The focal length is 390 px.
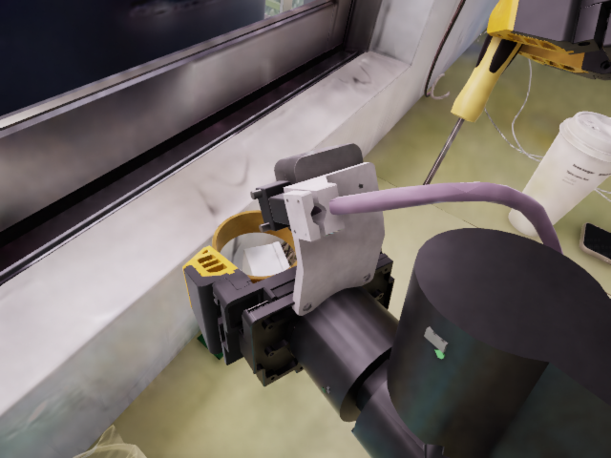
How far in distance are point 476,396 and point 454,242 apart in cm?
4.9

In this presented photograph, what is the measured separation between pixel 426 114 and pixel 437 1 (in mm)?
255

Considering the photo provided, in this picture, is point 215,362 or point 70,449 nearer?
point 70,449

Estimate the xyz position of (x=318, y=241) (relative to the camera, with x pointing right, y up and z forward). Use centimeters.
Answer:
(0.6, -0.6, 18.4)

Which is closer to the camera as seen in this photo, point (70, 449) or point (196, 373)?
point (70, 449)

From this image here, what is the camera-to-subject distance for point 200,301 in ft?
0.71

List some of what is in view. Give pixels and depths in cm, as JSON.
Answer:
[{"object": "yellow screwdriver", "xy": [470, 110], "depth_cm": 30.0}, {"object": "white paper cup", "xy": [563, 185], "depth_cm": 52.3}, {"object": "black phone", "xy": [599, 247], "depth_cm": 59.6}]

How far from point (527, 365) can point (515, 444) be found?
33mm

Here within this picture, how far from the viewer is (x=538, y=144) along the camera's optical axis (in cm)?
80.2

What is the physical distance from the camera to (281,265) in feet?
1.27

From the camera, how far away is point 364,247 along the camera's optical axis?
20.1 centimetres

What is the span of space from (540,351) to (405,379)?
0.157 feet

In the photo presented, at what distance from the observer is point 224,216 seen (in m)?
0.35

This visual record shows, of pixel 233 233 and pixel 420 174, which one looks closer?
pixel 233 233

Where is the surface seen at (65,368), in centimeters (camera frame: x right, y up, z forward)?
(-15.4, -9.0, 24.8)

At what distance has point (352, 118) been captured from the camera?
0.51 m

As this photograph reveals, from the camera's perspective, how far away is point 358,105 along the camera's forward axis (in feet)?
1.72

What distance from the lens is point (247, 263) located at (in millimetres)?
385
